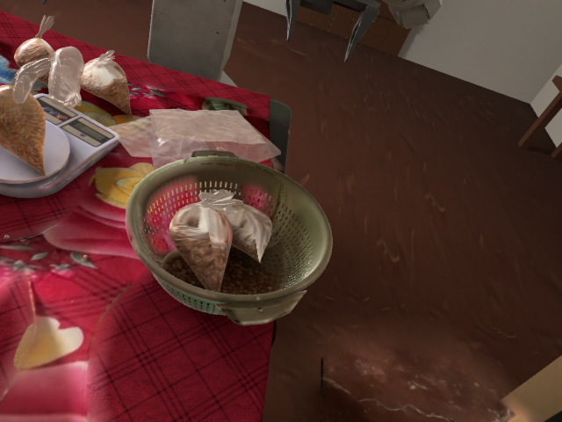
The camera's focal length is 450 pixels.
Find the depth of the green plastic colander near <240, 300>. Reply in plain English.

Around 0.473 m.

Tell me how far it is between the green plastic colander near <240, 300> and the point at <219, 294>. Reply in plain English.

0.023 m or so.

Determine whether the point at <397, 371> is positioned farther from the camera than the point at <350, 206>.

no

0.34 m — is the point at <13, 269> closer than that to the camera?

no

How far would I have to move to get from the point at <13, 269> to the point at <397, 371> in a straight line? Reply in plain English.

The distance is about 1.233 m.

